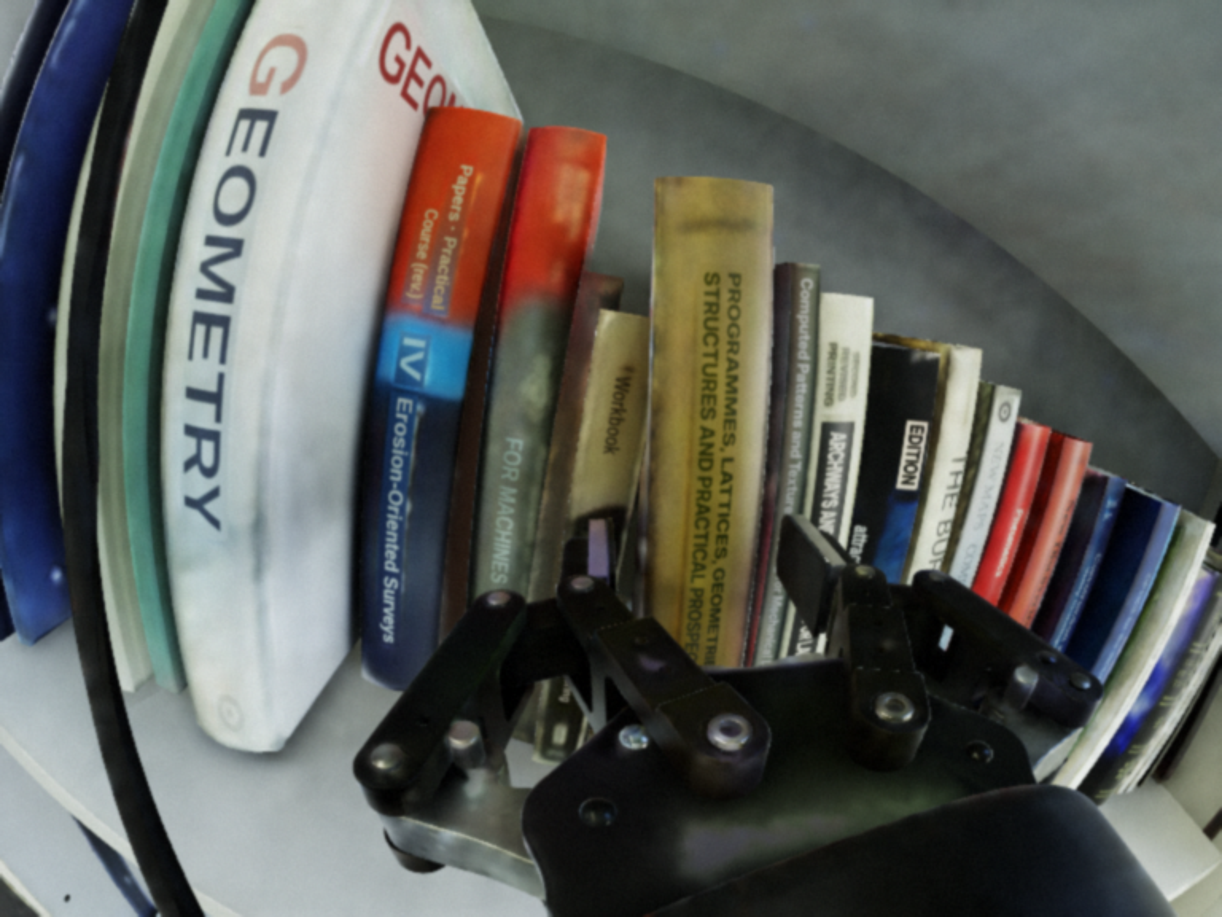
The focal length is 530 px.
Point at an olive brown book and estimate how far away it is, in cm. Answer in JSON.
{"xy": [684, 441], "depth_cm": 12.7}
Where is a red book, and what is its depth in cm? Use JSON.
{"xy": [1012, 503], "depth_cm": 19.7}
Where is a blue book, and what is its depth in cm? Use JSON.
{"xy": [1143, 518], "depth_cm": 18.2}
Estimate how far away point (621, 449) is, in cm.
17.6
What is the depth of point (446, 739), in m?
0.073
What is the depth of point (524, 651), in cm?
11.0
